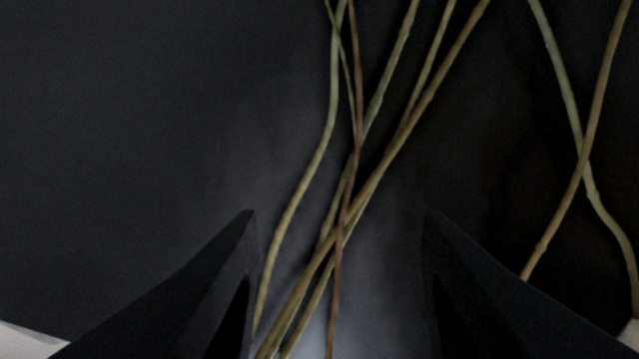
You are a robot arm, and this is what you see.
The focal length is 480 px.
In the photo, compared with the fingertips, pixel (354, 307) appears lower.
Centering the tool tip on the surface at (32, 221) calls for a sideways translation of 15 centimetres to the left.
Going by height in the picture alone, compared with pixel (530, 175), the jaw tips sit lower.
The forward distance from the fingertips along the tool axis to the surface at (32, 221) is 9 centimetres.
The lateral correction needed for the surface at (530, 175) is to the right.
